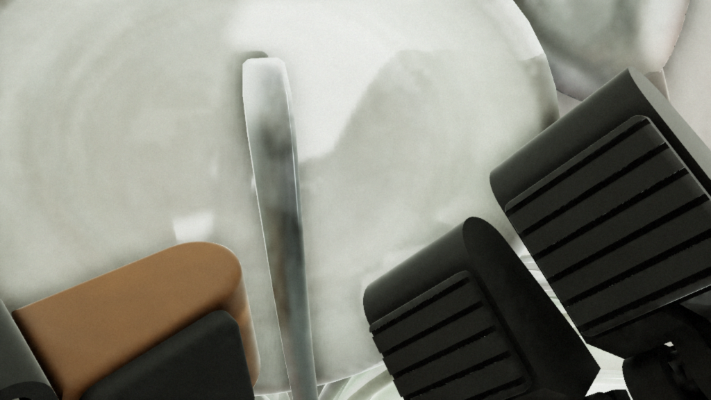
1. Checking: how far is the spot at pixel (446, 294) from the teaspoon seen at (271, 87)? Measure in meters. Number only.
0.039
2. What's the distance from my viewpoint to the teaspoon seen at (271, 87)? Measure in meters. Number only.
0.076
3. Camera distance of the spot at pixel (446, 294)? Measure in meters. Number only.
0.074
4. If I drew a straight line from the spot at pixel (471, 322) to the spot at pixel (393, 107), how long would it be? Measure in meters. Number only.
0.038
5. Find the real distance, not the image one, between the spot at pixel (578, 368) and the spot at pixel (587, 152). Measure in meters. Number only.
0.033
6. Does the spot at pixel (393, 107) fall at a range of less than 0.05m from the camera? Write 1 for yes and 0 for no.
0
7. Which has the lower depth value, the spot at pixel (435, 154) or the spot at pixel (471, 322)?
spot at pixel (471, 322)
